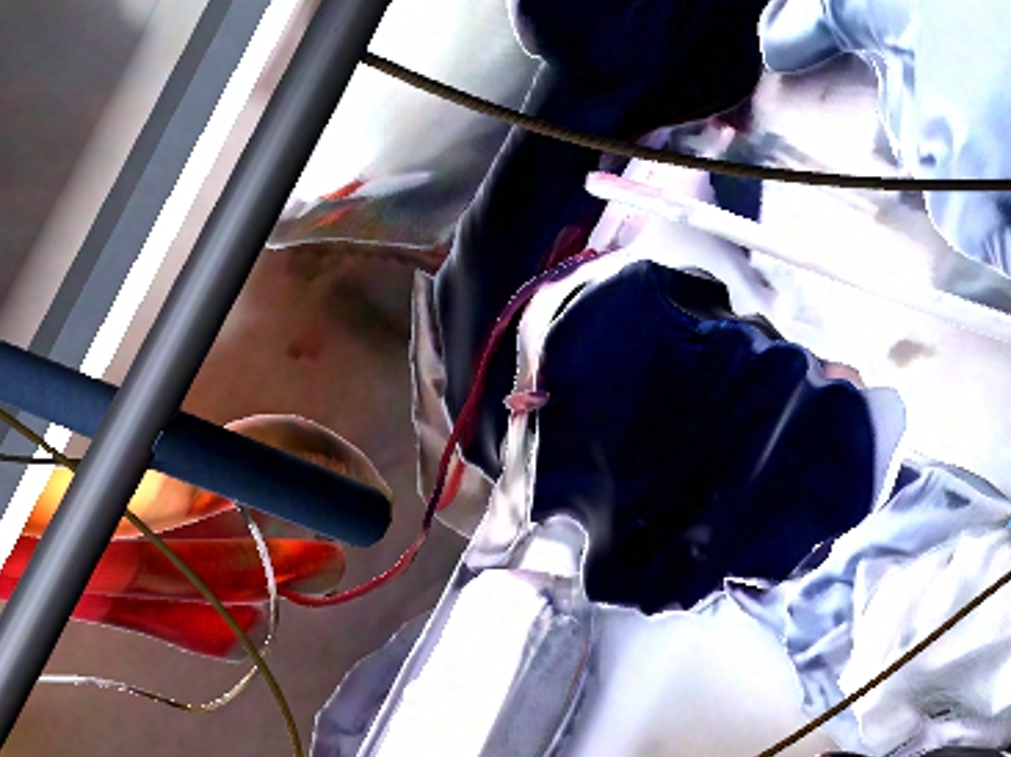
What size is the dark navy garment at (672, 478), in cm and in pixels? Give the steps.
Real span: about 29.1 cm
Edge pixels: (595, 602), (770, 323)
Apparent span = sqrt((770 - 595)^2 + (602 - 323)^2) = 329 px
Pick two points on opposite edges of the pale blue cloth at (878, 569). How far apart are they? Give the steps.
Real span: about 22.7 cm
Edge pixels: (781, 640), (995, 486)
Apparent span = sqrt((995 - 781)^2 + (640 - 486)^2) = 264 px
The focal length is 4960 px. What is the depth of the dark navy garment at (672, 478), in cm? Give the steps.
Depth = focal length * real span / apparent span = 4960 * 29.1 / 329 = 438.7 cm
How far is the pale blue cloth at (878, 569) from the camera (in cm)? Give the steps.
Depth = focal length * real span / apparent span = 4960 * 22.7 / 264 = 426.5 cm
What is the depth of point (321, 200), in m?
4.49
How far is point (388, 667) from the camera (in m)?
4.63
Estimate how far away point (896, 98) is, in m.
4.34
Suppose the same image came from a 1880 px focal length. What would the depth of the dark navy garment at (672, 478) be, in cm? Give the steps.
Depth = focal length * real span / apparent span = 1880 * 29.1 / 329 = 166.3 cm
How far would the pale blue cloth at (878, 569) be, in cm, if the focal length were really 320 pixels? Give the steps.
Depth = focal length * real span / apparent span = 320 * 22.7 / 264 = 27.5 cm
